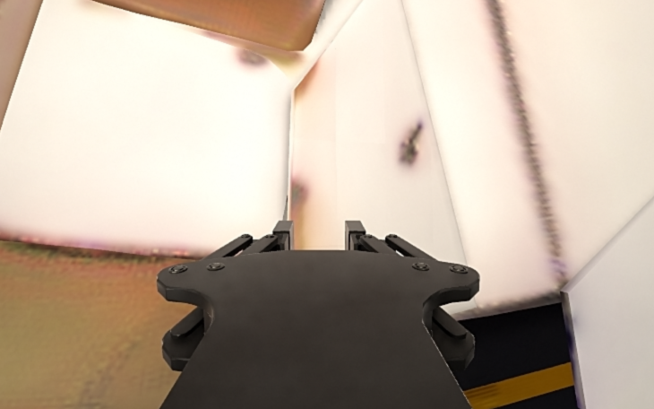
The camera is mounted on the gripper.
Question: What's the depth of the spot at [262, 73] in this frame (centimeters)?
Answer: about 26.7 centimetres

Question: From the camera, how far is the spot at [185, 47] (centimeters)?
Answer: about 25.1 centimetres

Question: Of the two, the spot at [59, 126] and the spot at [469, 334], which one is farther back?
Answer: the spot at [59, 126]

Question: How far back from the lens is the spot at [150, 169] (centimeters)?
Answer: about 23.8 centimetres

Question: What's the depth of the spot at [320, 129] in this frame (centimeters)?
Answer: about 26.6 centimetres

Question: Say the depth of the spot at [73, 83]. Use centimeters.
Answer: about 22.8 centimetres

